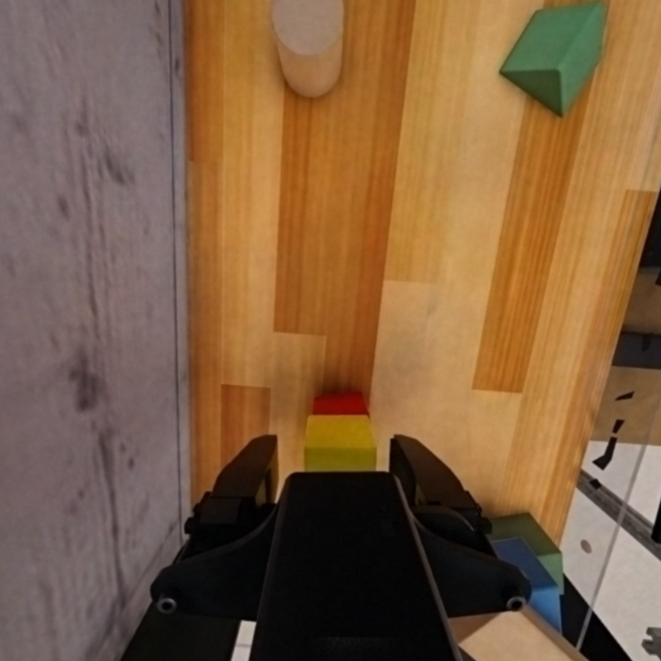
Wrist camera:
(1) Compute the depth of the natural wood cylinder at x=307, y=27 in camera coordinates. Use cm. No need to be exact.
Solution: approximately 12 cm
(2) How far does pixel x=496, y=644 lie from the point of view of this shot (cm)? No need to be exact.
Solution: approximately 12 cm
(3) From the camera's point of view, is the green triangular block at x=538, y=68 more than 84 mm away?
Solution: yes
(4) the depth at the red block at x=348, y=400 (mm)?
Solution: approximately 167 mm
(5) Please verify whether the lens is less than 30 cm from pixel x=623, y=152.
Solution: yes
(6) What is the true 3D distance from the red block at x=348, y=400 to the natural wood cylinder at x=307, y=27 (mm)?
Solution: approximately 166 mm
